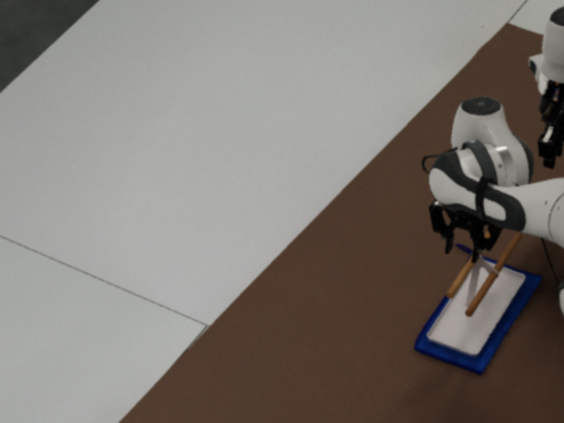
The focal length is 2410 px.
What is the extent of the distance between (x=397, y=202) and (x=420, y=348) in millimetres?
414

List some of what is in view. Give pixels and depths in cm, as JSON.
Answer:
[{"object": "white towel rack", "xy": [471, 294], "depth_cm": 455.6}, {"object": "blue towel", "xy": [532, 281], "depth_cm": 464.0}]

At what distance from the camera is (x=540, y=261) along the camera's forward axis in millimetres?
4693

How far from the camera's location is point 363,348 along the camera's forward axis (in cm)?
450.5

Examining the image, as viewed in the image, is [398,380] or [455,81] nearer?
[398,380]

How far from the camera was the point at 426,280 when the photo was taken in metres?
4.645

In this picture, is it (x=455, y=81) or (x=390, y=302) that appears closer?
(x=390, y=302)

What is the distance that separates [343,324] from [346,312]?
31 mm

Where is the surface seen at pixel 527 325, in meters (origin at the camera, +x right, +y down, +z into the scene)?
(0.464, 0.215, 4.560)

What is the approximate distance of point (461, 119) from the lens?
4.181m

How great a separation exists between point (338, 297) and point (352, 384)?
9.06 inches

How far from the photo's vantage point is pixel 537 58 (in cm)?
460.3

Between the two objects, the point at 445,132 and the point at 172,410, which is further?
the point at 445,132

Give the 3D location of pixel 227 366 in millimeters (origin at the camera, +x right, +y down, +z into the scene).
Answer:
(-102, 287, 4462)

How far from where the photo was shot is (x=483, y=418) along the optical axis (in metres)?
4.378

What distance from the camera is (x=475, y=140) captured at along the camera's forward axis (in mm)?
4152

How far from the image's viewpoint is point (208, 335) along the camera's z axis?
4520 millimetres

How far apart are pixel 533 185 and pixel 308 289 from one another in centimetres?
75.5
